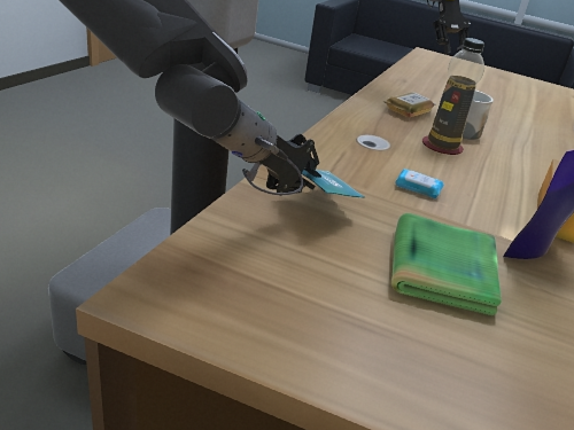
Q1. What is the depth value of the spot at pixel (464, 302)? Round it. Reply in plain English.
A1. Maybe 26 in.

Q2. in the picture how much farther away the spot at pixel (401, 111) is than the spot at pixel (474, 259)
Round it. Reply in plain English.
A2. Something like 21 in.

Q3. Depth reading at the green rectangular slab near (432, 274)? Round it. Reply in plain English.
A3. 27 in, roughly.

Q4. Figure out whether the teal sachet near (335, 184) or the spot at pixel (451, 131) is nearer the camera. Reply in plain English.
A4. The closer one is the teal sachet near (335, 184).

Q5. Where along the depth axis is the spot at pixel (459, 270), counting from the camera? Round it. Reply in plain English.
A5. The depth is 27 in.

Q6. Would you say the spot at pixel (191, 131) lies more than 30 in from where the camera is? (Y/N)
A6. Y

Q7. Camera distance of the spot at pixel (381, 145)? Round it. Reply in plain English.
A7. 43 in.

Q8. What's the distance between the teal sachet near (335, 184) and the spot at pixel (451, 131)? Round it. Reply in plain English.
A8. Roughly 16 in in a straight line.

